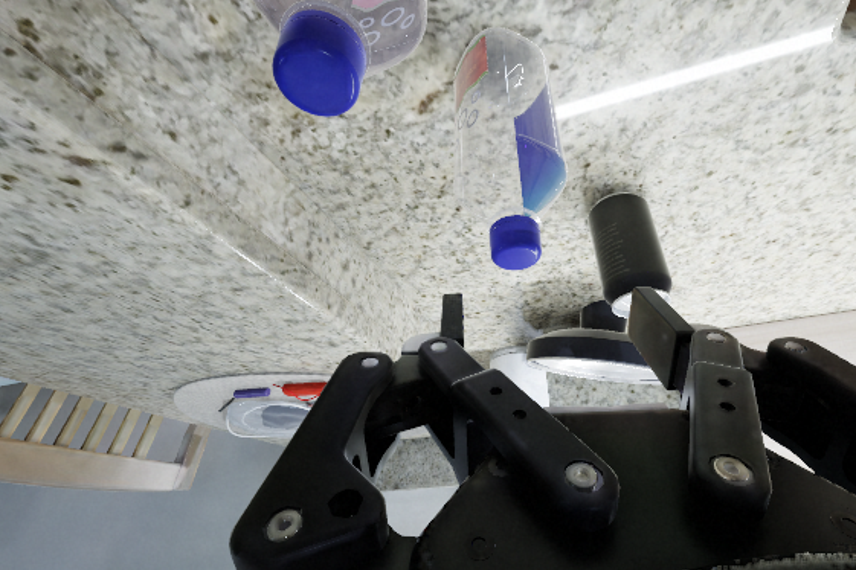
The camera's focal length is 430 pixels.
the water bottle at (489, 80) lateral side relative to the gripper: left
lateral correction for the soda can at (624, 253): right
point (319, 38) L/R of the gripper: left
jaw tips to the soda can at (624, 253) forward along the gripper's pointing direction (millimeters): 228
